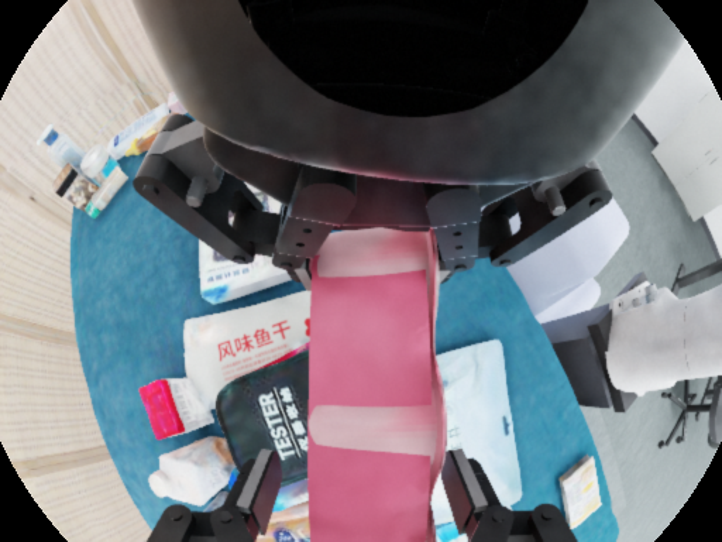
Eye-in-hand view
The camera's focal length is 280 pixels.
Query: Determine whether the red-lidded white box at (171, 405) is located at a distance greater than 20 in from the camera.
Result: No.
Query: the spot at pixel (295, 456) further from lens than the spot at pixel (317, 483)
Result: Yes.
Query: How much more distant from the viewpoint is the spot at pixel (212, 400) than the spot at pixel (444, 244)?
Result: ~7.9 in.
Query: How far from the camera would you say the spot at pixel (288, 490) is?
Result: ~9.0 in.
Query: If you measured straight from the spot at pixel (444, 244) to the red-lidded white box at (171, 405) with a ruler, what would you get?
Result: ~12.2 in.
